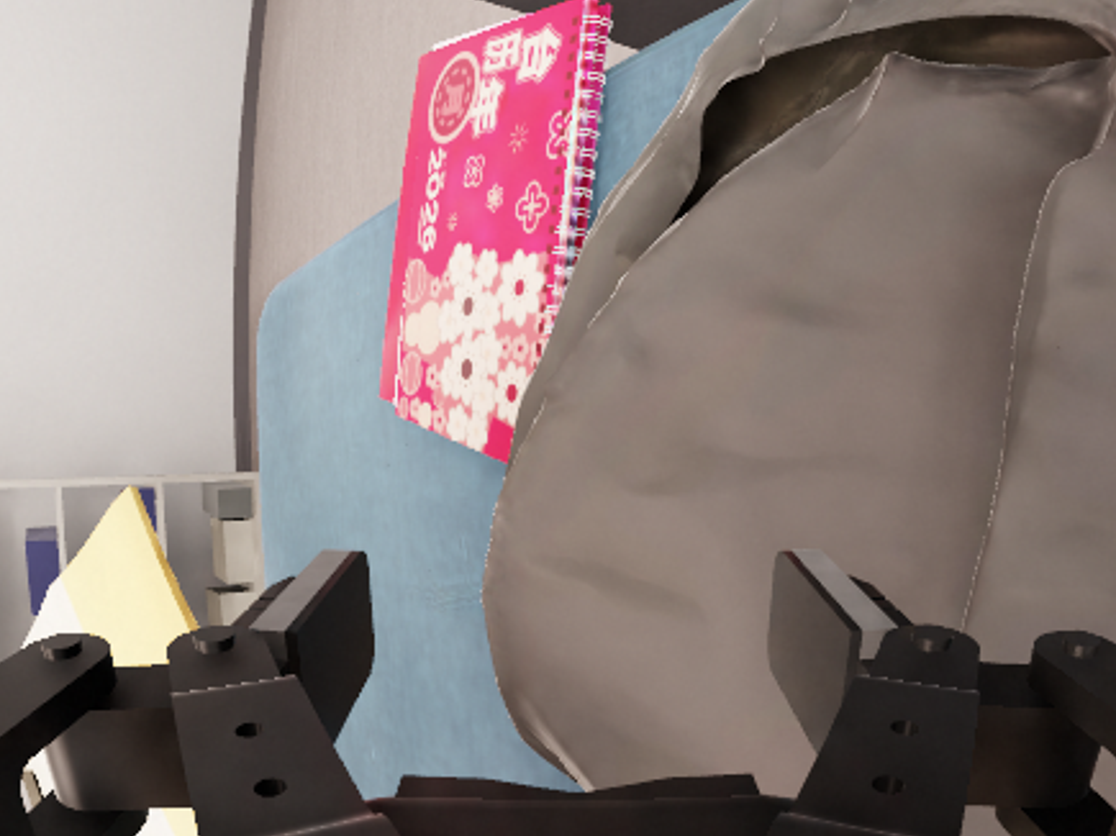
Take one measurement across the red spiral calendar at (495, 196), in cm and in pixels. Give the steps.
Real span ≈ 20.8 cm
Endpoints: (462, 443), (519, 18)
Span in pixels = sqrt((519 - 462)^2 + (443 - 18)^2) = 429 px
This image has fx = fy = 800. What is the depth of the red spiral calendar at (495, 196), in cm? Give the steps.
Distance = focal length * real span / span in pixels = 800 * 20.8 / 429 = 38.8 cm
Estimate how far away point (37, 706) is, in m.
0.066
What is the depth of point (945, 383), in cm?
19.5
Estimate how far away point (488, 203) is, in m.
0.370
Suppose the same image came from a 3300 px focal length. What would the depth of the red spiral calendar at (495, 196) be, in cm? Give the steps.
Distance = focal length * real span / span in pixels = 3300 * 20.8 / 429 = 160.0 cm
